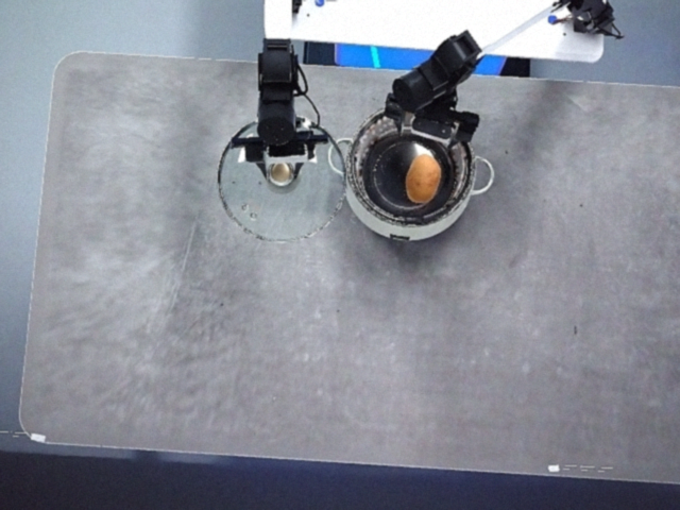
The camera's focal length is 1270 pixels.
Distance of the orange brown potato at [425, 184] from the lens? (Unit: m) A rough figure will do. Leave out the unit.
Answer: 2.4
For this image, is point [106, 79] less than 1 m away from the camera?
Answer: no
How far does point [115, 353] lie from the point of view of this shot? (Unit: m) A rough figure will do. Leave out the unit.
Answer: 2.4
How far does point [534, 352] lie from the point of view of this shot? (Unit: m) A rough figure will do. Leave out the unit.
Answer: 2.4
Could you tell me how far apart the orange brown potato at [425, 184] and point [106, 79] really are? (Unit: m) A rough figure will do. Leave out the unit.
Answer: 0.7
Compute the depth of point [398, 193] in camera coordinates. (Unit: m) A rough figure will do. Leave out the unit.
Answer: 2.4
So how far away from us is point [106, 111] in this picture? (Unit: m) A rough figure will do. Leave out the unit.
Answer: 2.5
